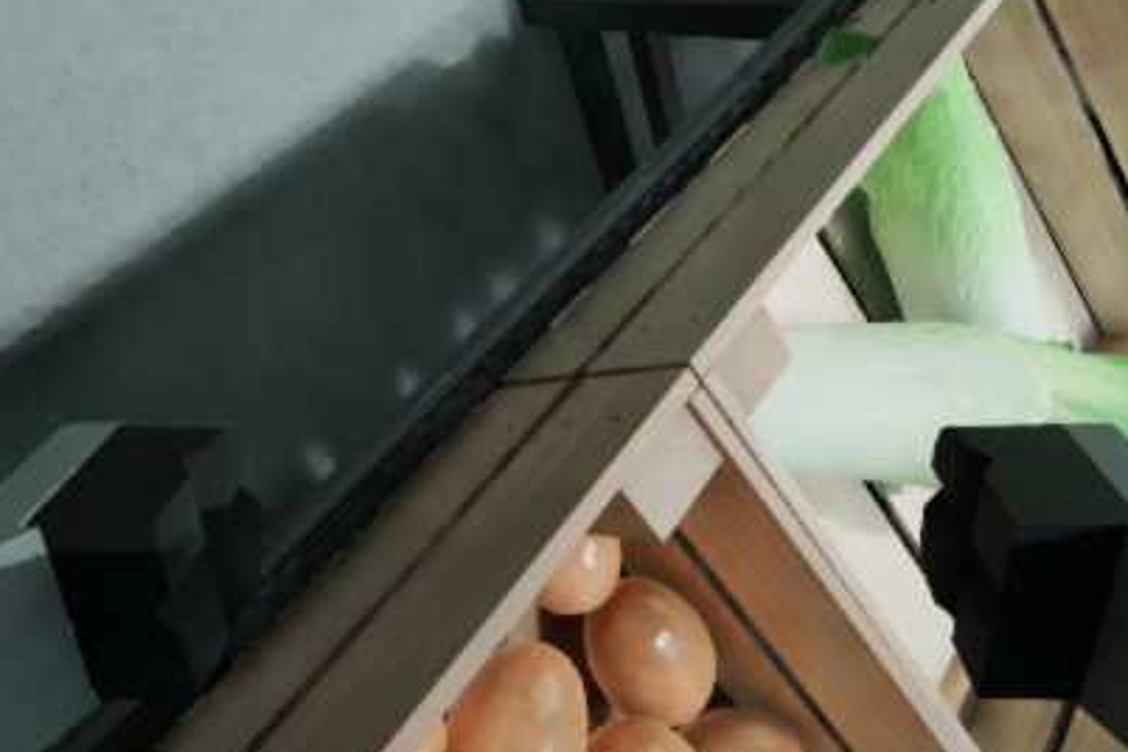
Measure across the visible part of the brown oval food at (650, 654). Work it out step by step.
Real size: about 4.9 cm
Edges: (607, 698), (694, 612)
Size in the image = sqrt((694 - 607)^2 + (698 - 612)^2) = 122 px
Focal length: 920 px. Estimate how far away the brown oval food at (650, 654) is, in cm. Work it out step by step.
Depth = focal length * real size / size in the image = 920 * 4.9 / 122 = 37.0 cm
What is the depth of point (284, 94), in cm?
70.3
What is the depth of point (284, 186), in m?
0.721
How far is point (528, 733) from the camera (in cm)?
32.1
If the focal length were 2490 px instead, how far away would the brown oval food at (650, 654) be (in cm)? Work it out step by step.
Depth = focal length * real size / size in the image = 2490 * 4.9 / 122 = 100.0 cm
